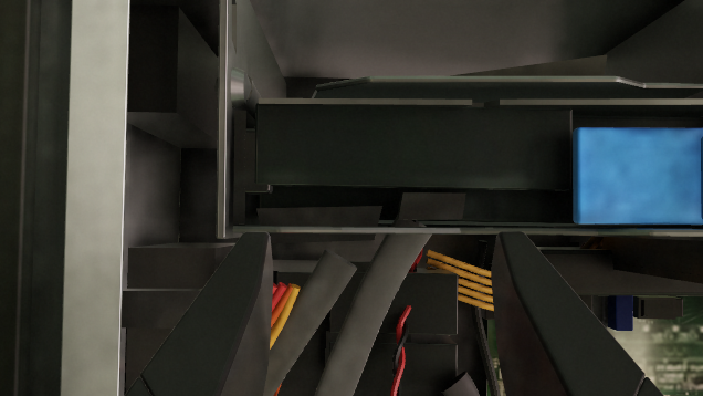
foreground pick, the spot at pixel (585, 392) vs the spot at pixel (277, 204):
spot at pixel (585, 392)
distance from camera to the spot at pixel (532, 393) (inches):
4.3
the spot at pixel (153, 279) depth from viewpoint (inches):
9.7
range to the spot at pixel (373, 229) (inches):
6.4
